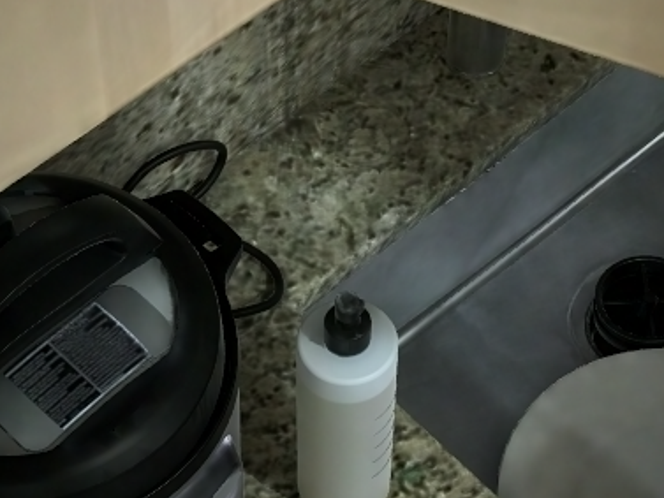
Prompt: Find the depth of the black sink stopper @ (x=649, y=312). Use feet. Use a full sentence.
Response: The distance between the lens and the black sink stopper @ (x=649, y=312) is 5.5 ft.

Prompt: Which has the lower depth value, the black power cord @ (x=132, y=180) or the spot at (x=578, y=264)? Use a full sentence.
Response: Of the black power cord @ (x=132, y=180) and the spot at (x=578, y=264), the shallower in depth is the black power cord @ (x=132, y=180).

Prompt: Would you say the spot at (x=497, y=205) is behind the translucent white bottle @ (x=358, y=477), depth-wise, from the camera's view? Answer yes or no.
Response: yes

